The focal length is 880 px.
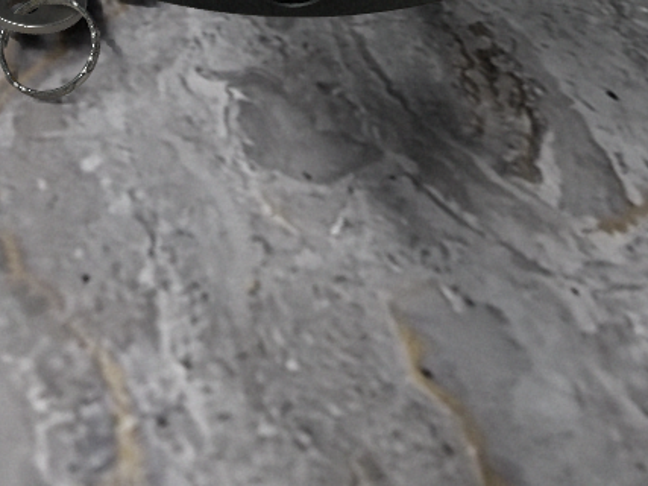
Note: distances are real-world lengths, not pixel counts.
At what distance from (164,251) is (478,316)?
5.0 cm

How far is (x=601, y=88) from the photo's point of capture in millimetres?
166

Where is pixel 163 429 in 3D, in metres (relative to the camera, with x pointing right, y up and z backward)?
(-0.022, -0.025, -0.120)

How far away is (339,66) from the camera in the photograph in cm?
16.5

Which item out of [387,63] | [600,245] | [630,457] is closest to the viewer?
[630,457]

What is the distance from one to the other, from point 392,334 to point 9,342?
0.183 ft

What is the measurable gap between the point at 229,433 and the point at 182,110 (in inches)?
2.46

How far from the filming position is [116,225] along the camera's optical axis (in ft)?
0.46

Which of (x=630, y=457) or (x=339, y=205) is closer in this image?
(x=630, y=457)

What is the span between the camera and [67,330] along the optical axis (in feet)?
0.42

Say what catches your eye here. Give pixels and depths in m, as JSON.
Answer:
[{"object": "key", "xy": [35, 23], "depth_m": 0.154}]

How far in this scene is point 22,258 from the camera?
0.14 meters

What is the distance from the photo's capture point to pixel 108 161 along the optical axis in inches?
5.83

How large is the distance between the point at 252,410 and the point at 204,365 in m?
0.01

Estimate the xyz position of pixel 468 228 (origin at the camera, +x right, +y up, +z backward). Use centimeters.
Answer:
(2.4, 0.2, -14.4)

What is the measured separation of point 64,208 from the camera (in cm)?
14.2

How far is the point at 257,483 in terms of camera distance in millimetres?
116

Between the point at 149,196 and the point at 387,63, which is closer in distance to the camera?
the point at 149,196
